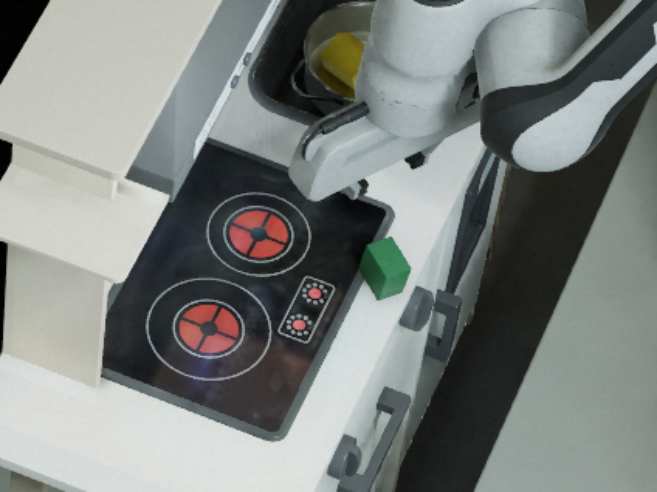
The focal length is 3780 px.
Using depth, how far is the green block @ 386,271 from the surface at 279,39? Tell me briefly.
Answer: I get 30cm.
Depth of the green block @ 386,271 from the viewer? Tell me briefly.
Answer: Approximately 325cm.
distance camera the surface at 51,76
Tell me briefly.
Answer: 288cm from the camera.
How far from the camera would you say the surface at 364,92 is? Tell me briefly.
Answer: Estimated at 314cm.
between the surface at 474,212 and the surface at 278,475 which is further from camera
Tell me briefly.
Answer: It's the surface at 474,212.
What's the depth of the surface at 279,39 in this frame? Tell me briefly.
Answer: 345cm, roughly.
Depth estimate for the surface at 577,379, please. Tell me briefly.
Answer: Maybe 339cm.
